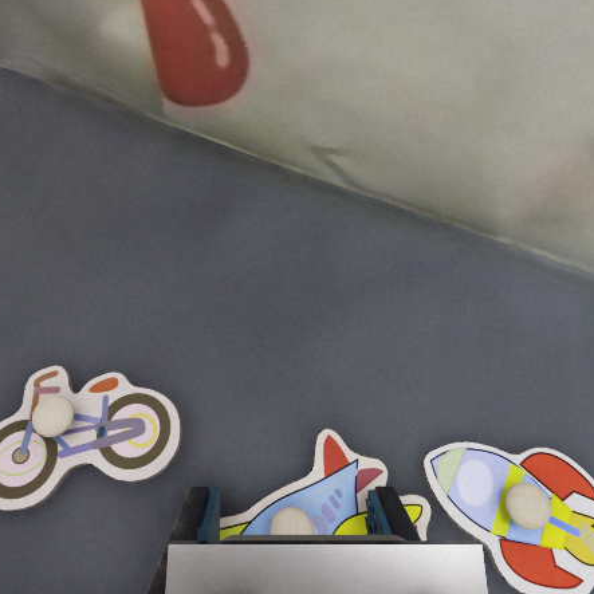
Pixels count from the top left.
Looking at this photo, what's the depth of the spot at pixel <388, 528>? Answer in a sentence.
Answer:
Judging by eye, the spot at pixel <388, 528> is 0.132 m from the camera.
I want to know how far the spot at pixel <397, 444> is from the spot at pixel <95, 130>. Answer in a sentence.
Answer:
From the spot at pixel <397, 444> to the spot at pixel <95, 130> it is 0.190 m.
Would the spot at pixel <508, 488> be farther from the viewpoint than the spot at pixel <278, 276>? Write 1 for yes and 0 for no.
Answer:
0
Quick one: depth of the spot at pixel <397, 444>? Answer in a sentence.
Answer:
The spot at pixel <397, 444> lies at roughly 0.177 m from the camera.
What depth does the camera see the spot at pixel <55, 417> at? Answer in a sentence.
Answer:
The image puts the spot at pixel <55, 417> at a depth of 0.164 m.
